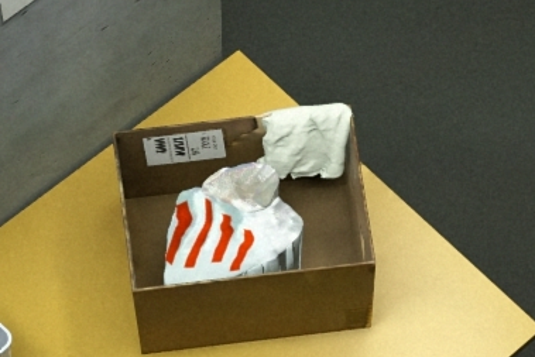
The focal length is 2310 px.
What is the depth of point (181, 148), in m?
4.592
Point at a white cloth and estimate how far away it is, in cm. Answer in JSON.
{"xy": [308, 133], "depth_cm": 457.3}
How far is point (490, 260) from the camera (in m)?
5.606
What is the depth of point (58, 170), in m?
4.718
